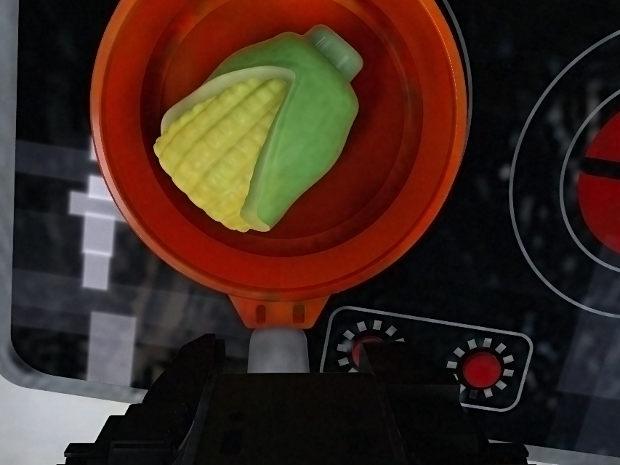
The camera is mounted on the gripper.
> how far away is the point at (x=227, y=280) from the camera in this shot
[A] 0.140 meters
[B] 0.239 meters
[A] 0.140 meters
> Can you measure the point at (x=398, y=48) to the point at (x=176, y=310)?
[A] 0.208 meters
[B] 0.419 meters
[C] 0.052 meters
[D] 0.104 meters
[D] 0.104 meters
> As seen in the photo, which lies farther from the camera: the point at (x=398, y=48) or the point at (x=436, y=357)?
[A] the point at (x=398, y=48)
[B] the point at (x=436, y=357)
[B] the point at (x=436, y=357)
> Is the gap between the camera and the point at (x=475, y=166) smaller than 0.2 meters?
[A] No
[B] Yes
[B] Yes
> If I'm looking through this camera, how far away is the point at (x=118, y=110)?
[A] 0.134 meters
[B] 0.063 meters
[A] 0.134 meters
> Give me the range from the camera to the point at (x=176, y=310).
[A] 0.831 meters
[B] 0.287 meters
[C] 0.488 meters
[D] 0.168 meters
[D] 0.168 meters
